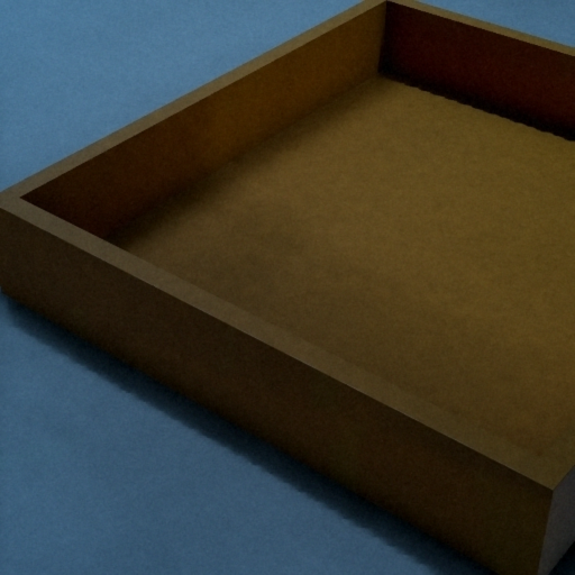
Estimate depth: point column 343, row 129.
0.503 m
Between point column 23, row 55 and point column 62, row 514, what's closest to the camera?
point column 62, row 514
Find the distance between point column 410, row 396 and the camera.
0.311 m
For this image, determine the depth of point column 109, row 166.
0.422 m
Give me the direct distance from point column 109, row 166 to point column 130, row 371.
0.084 m
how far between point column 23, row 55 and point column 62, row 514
0.309 m
